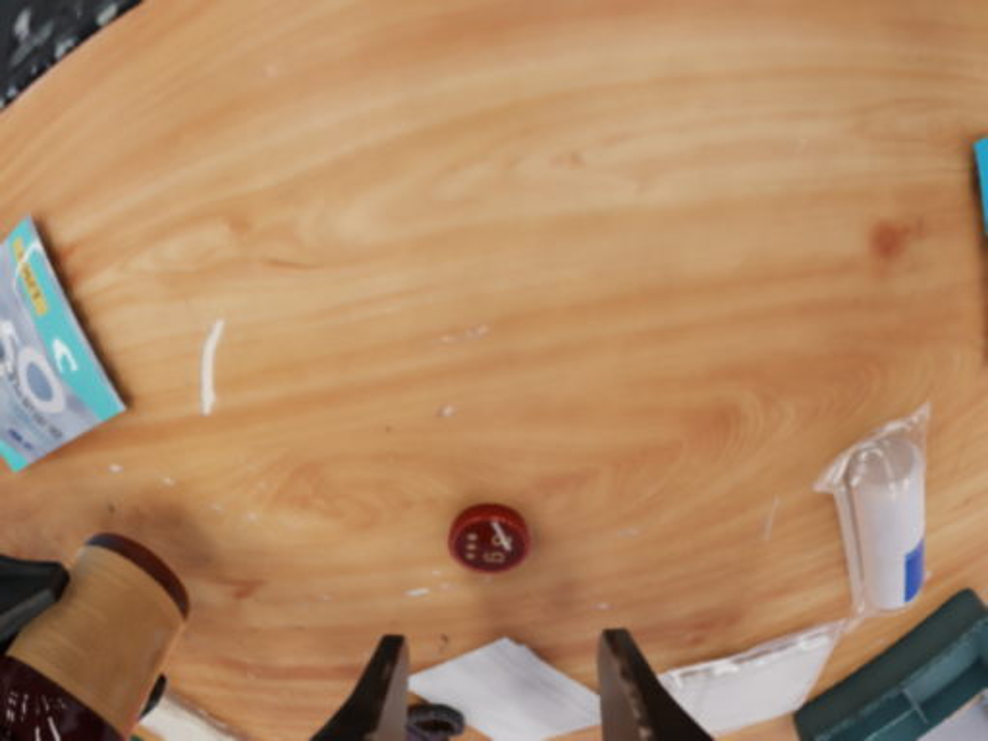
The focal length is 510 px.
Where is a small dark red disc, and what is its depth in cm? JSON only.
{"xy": [487, 537], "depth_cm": 15.1}
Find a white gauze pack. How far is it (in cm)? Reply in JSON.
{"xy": [790, 674], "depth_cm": 19.3}
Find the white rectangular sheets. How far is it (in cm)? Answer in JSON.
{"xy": [500, 689], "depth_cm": 19.9}
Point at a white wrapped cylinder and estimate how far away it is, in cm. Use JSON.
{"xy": [867, 510], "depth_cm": 13.4}
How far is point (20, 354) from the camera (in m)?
0.12
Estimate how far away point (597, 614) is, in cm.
18.1
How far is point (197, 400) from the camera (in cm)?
14.1
